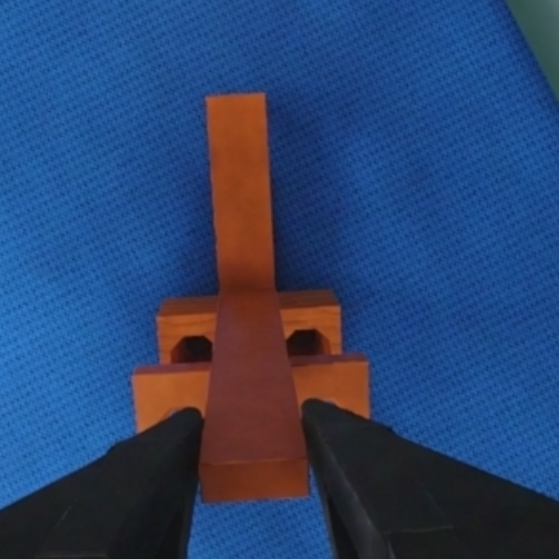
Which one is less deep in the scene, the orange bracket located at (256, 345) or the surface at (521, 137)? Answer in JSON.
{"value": "orange bracket located at (256, 345)"}
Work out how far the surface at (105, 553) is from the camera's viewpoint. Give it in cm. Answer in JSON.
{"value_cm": 8.8}
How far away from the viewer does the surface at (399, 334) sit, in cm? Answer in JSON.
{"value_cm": 30.2}
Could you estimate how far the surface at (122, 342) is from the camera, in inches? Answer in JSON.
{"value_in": 11.8}
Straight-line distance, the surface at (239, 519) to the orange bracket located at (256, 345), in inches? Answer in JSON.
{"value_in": 4.6}
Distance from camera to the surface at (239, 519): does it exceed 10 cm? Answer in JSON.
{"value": true}
